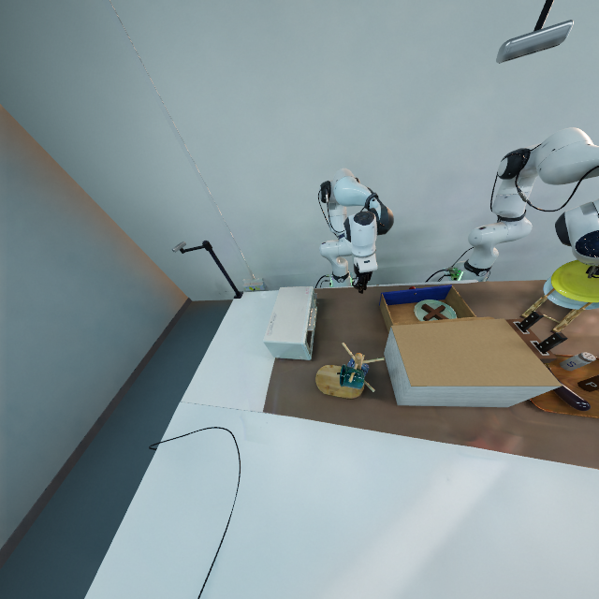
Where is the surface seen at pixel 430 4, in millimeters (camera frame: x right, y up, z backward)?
(562, 1261, -770)

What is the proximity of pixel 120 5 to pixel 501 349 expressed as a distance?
2247 mm

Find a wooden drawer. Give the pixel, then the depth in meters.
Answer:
(393, 312), 1.027 meters

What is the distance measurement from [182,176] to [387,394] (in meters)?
2.025

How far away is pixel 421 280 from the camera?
1838 millimetres

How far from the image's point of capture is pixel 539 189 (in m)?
1.168

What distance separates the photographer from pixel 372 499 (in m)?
0.585

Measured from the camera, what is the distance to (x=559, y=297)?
0.819 meters

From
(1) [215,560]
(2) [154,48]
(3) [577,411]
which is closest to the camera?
(1) [215,560]

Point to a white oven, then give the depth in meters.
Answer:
(288, 331), 0.850 meters

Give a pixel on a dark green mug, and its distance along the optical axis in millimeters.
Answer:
(359, 383), 614 millimeters

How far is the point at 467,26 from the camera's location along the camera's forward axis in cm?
79.5

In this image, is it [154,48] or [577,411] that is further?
[154,48]

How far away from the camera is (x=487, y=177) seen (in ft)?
3.816

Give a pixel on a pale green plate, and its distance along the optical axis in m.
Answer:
(419, 314), 0.976 m

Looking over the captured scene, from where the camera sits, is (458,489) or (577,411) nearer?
(458,489)

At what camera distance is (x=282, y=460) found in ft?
2.296

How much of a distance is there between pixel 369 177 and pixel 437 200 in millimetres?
530

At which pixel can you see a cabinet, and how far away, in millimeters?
[460,352], 598 millimeters

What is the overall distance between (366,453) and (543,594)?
430mm

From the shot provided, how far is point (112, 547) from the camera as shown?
641 mm

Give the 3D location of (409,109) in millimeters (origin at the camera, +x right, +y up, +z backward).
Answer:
(610, 1051, -1000)
